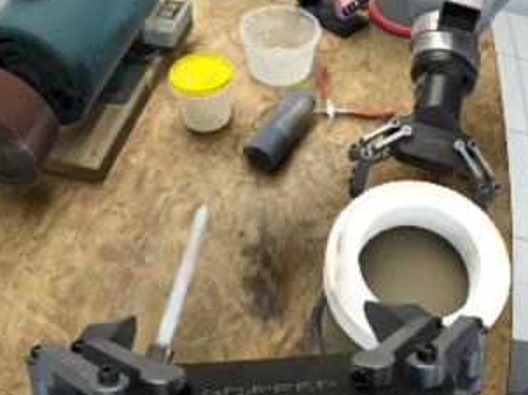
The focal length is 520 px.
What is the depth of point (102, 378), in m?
0.114
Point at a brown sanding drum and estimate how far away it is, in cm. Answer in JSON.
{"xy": [6, 140], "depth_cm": 49.8}
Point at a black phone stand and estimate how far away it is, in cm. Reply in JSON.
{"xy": [324, 6], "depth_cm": 77.0}
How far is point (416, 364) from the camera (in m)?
0.113
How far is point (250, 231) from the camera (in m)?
0.558
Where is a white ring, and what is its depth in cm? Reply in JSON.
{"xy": [469, 238], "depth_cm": 29.2}
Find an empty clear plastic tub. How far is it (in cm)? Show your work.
Location: (264, 28)
Opposite edges: (243, 45), (316, 45)
Apparent size = 316 - 243 = 73 px
True size ≈ 9.3 cm
Depth = focal length · true size / apparent size = 520 · 9.3 / 73 = 66.2 cm
